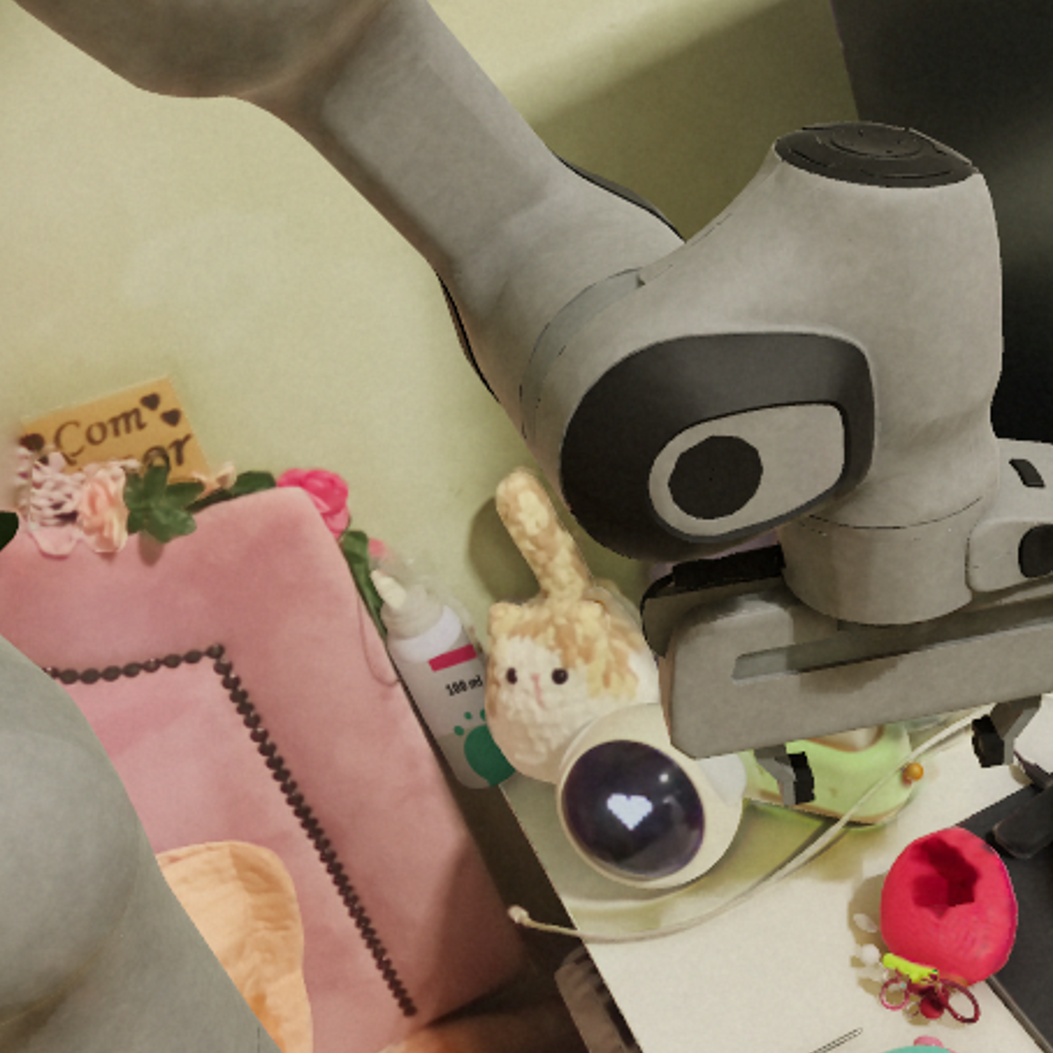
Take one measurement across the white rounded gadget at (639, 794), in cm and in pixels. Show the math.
Actual span: about 10.0 cm
Opposite edges: (568, 748), (725, 850)
Span in pixels = sqrt((725 - 568)^2 + (850 - 748)^2) = 187 px
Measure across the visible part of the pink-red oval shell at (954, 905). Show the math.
Actual span: about 7.0 cm
Opposite edges: (879, 905), (1018, 905)
Span in pixels = 1018 - 879 = 139 px
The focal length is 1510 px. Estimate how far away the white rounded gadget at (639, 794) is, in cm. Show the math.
Distance from the camera = focal length * actual span / span in pixels = 1510 * 10.0 / 187 = 80.7 cm
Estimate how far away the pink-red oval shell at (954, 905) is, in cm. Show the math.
Distance from the camera = focal length * actual span / span in pixels = 1510 * 7.0 / 139 = 76.0 cm
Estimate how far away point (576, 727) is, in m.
0.843
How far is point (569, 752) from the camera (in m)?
0.813
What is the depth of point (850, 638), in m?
0.623
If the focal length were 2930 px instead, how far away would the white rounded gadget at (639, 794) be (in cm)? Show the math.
Distance from the camera = focal length * actual span / span in pixels = 2930 * 10.0 / 187 = 156.7 cm
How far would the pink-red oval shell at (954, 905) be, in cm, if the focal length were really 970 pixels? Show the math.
Distance from the camera = focal length * actual span / span in pixels = 970 * 7.0 / 139 = 48.8 cm
